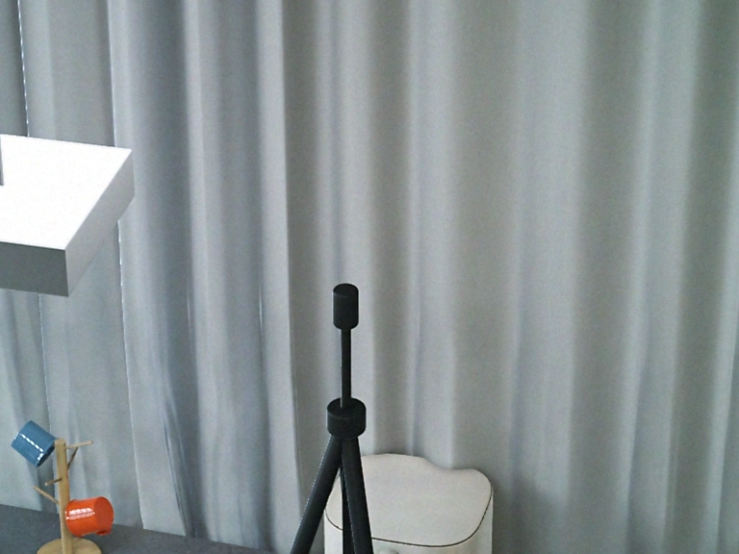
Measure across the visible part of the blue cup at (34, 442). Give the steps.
True span ≈ 6.5 cm
Opposite edges: (23, 456), (45, 430)
Span in pixels = sqrt((45 - 23)^2 + (456 - 430)^2) = 34 px
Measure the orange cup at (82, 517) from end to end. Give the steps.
True span ≈ 9.3 cm
Opposite edges: (65, 520), (113, 514)
Span in pixels = sqrt((113 - 65)^2 + (520 - 514)^2) = 48 px
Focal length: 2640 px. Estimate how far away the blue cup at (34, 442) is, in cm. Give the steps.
Depth = focal length * true span / span in pixels = 2640 * 6.5 / 34 = 504.7 cm
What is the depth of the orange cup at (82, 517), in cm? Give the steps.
Depth = focal length * true span / span in pixels = 2640 * 9.3 / 48 = 511.5 cm
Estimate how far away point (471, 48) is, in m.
4.51
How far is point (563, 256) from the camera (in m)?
4.65
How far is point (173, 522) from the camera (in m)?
5.25
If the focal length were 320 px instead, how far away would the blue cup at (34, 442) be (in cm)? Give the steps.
Depth = focal length * true span / span in pixels = 320 * 6.5 / 34 = 61.2 cm
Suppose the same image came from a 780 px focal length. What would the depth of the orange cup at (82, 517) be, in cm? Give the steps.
Depth = focal length * true span / span in pixels = 780 * 9.3 / 48 = 151.1 cm
